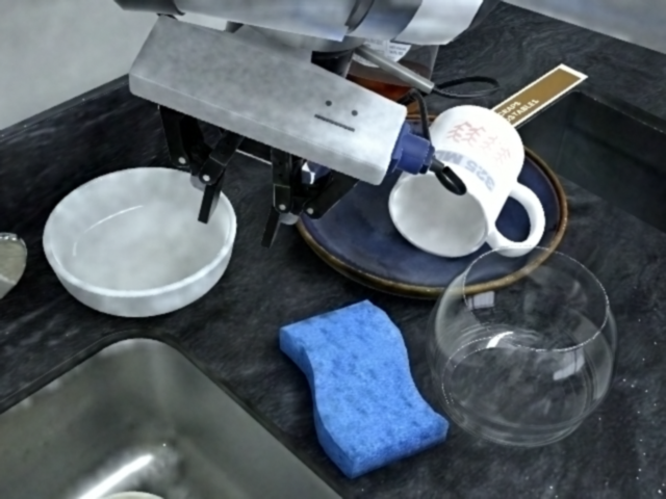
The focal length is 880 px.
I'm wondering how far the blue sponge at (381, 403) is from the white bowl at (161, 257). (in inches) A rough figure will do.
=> 9 inches
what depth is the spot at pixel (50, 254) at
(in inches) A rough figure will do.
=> 24 inches
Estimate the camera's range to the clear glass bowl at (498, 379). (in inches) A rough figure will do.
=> 20 inches
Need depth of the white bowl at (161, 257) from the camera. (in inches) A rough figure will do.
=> 27 inches
